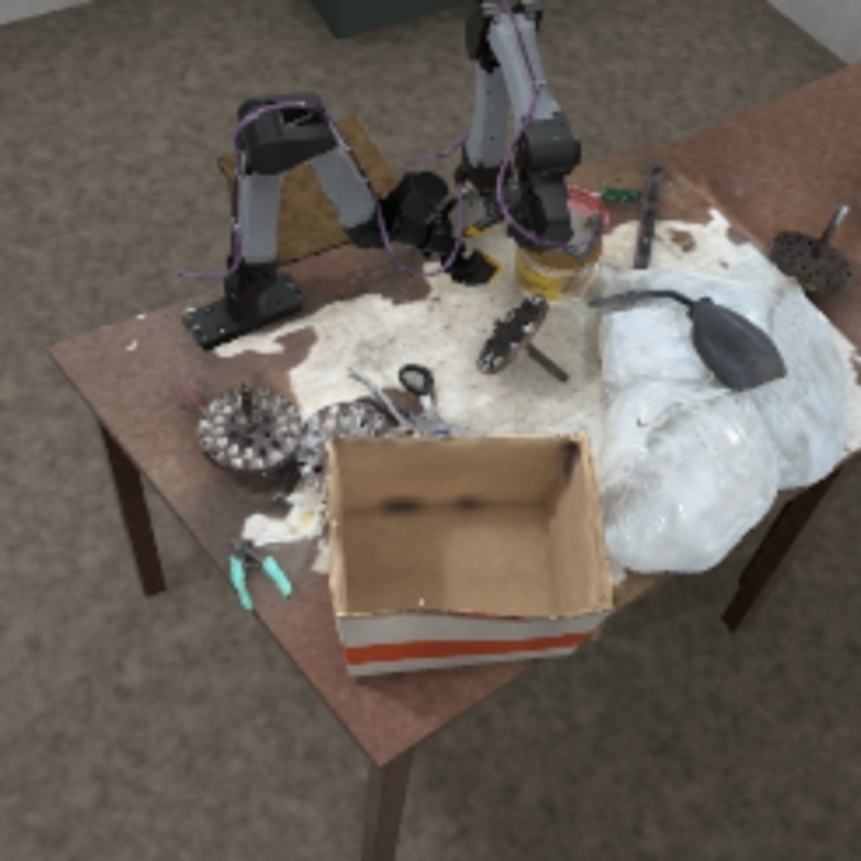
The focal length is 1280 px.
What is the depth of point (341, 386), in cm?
207.5
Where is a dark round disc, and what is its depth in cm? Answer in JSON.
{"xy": [834, 274], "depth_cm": 228.8}
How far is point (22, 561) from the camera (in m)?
2.789
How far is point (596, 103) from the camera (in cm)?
368.2
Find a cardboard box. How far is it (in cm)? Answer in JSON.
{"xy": [421, 509], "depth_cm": 196.2}
